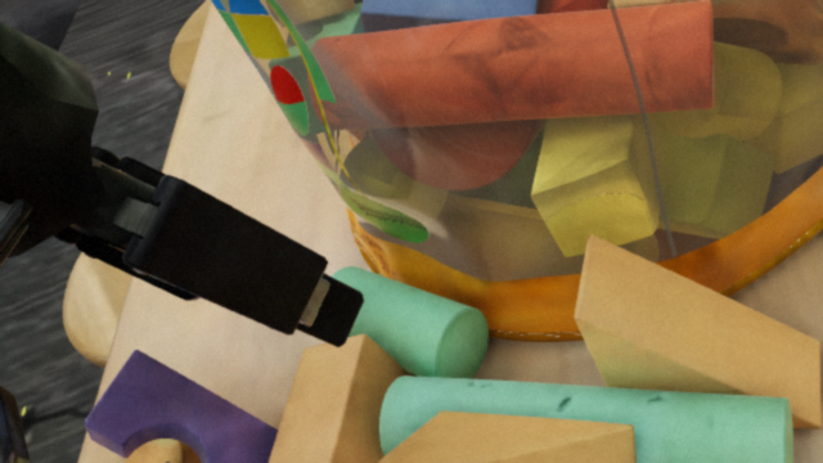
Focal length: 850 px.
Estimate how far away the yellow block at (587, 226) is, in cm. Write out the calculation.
Actual size ≈ 3.7 cm
Edges: (553, 236), (646, 209)
Apparent size = √((646 - 553)² + (236 - 209)²) = 97 px
Depth = focal length × actual size / apparent size = 850 × 3.7 / 97 = 32.4 cm
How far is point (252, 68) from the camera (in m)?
0.64
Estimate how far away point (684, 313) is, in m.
0.31
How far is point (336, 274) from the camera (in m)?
0.41
